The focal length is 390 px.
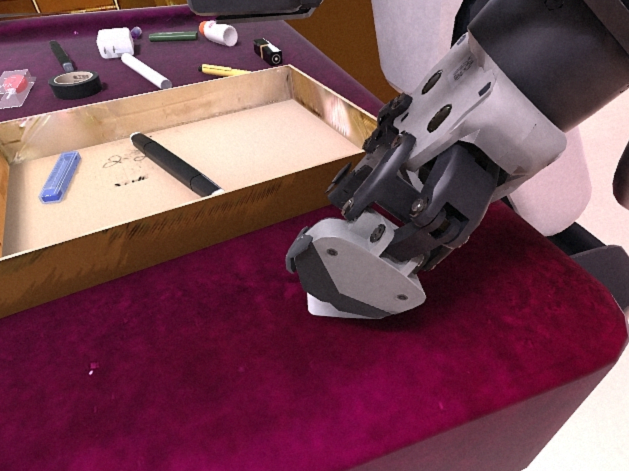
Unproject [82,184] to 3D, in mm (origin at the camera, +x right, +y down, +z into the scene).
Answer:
(-200, -44, 338)

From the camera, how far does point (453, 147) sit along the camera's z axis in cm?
14.0

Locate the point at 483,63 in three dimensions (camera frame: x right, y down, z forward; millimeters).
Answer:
(59, -60, 138)

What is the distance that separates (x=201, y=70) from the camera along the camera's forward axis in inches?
21.86

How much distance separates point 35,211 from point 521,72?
342 millimetres

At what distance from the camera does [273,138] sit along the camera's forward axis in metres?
0.398

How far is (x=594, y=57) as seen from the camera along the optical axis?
0.121 m

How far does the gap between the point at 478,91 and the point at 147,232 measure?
0.203m

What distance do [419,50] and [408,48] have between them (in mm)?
20

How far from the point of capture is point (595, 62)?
0.121 metres

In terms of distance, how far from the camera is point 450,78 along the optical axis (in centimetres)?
16.0

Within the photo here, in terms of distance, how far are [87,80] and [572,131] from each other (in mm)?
685

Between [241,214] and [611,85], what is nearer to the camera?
[611,85]

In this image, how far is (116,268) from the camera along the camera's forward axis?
0.823 feet

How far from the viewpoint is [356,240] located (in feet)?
0.516

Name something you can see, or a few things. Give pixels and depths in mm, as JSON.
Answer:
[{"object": "clear box", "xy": [4, 88], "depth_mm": 476}, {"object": "black tape roll", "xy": [74, 89], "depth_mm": 484}, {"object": "black marker", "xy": [183, 167], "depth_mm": 328}, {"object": "white charger", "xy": [106, 43], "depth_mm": 603}, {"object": "green lighter", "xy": [173, 37], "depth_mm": 678}]

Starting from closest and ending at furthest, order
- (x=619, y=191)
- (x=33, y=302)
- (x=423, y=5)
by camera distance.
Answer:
(x=619, y=191), (x=33, y=302), (x=423, y=5)

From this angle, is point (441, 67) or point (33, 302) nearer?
point (441, 67)
